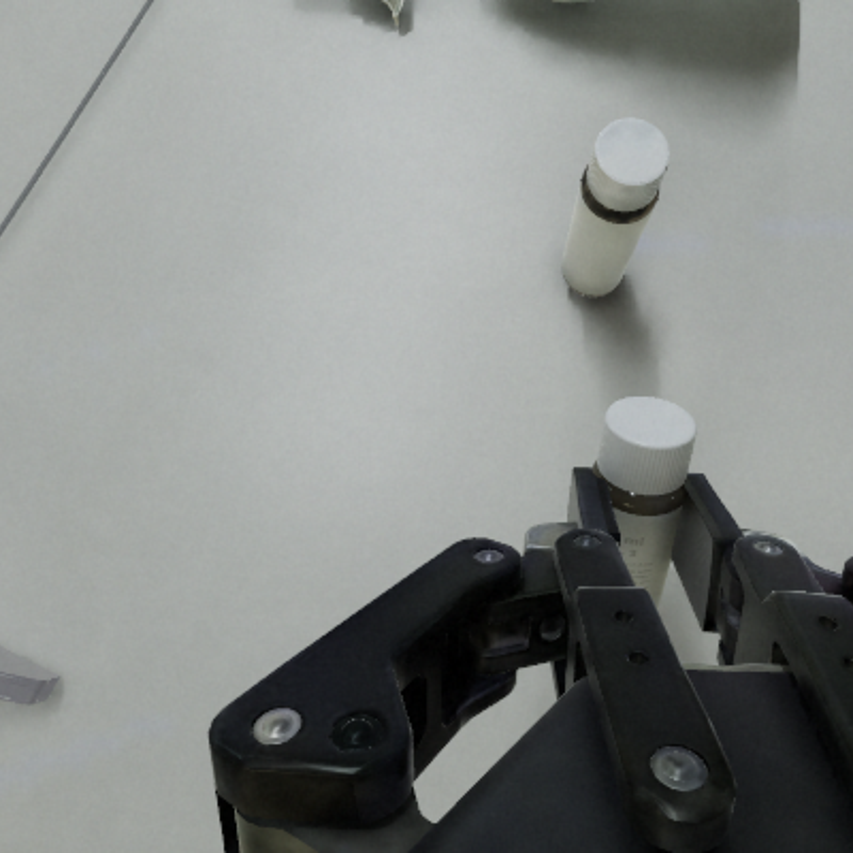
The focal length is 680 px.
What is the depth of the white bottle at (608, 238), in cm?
22.3
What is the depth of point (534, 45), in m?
0.281
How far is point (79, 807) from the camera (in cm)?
21.9
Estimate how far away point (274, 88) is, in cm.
27.2
